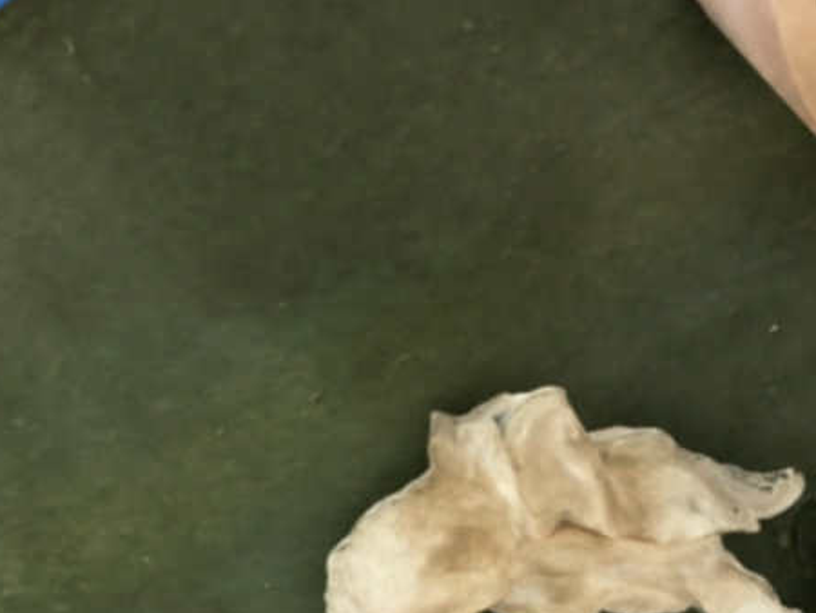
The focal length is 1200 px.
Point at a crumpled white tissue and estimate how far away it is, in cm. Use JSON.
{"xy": [539, 517], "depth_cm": 18.5}
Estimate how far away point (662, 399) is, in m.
0.228
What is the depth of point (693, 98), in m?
0.201
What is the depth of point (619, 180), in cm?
20.7
